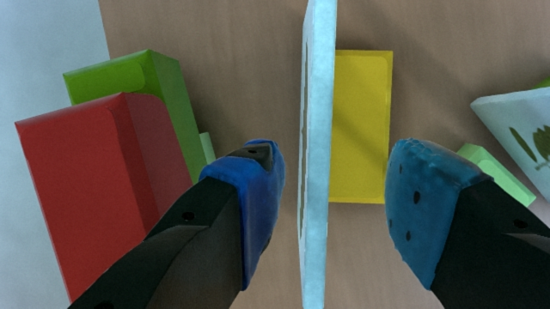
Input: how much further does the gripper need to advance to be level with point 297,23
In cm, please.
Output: Around 11.8 centimetres to go.
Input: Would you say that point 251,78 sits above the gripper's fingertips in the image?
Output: Yes.
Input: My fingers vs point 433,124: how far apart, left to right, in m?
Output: Something like 0.054 metres to the right.
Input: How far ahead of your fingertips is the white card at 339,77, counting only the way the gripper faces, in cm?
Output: I'd say 8.4 centimetres.
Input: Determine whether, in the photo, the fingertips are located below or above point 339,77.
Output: In the photo, the fingertips are below point 339,77.
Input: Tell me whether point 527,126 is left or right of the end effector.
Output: That's right.
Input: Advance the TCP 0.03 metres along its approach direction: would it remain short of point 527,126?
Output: yes
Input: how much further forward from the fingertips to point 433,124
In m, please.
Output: Estimated 0.093 metres.
